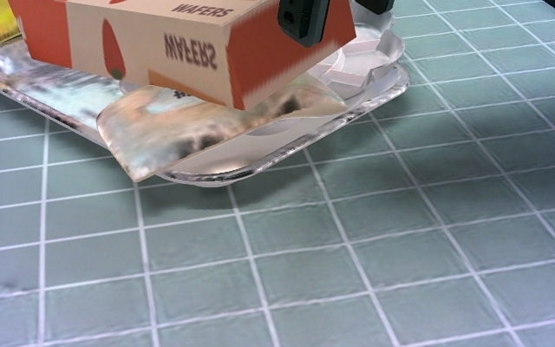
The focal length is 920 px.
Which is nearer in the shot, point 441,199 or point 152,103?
point 441,199

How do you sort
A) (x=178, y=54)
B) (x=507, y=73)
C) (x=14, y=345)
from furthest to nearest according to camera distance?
(x=507, y=73) > (x=178, y=54) > (x=14, y=345)

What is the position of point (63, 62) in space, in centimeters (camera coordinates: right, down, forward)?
(-13.6, -7.0, 58.4)

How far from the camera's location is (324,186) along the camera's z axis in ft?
1.54

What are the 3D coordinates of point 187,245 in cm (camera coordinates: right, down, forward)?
(-4.2, 3.4, 42.9)

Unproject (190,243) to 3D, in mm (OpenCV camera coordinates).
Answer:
(-41, 33, 431)

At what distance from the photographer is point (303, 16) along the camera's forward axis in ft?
1.36

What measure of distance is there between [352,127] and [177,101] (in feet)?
0.34

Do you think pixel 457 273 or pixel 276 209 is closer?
pixel 457 273

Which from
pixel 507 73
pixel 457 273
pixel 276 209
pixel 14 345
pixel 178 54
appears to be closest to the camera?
pixel 14 345

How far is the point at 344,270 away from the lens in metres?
0.41

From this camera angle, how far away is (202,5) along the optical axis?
1.556 ft

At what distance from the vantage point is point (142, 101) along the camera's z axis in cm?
49.6

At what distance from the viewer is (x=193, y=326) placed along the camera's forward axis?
14.90 inches

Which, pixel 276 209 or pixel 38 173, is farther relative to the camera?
pixel 38 173

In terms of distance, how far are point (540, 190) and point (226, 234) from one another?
0.518 feet

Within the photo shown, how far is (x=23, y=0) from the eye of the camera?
577 millimetres

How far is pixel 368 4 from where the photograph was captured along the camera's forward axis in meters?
0.47

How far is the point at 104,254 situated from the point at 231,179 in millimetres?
71

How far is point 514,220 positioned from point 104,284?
0.19 m

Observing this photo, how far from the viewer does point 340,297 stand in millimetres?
391

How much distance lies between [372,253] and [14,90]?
0.25m

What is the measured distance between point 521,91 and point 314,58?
0.14 m
